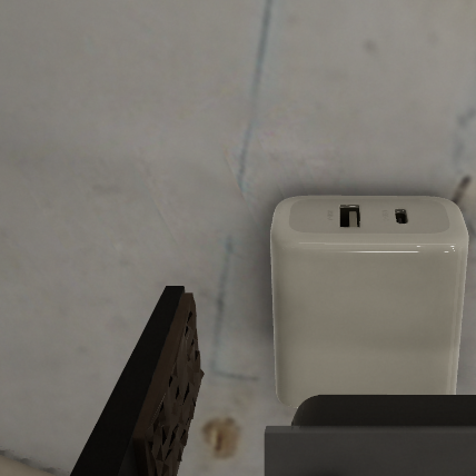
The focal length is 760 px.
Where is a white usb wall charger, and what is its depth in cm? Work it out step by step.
Pixel: (407, 275)
Opposite edges: (272, 301), (463, 301)
Size in the image = 463 - 272 = 191 px
Physical size ≈ 4.6 cm
Depth = focal length × physical size / size in the image = 760 × 4.6 / 191 = 18.3 cm
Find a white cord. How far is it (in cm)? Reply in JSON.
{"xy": [15, 469], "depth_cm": 23.1}
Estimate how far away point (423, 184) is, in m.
0.20
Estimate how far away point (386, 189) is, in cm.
19.9
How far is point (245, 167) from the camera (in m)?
0.20
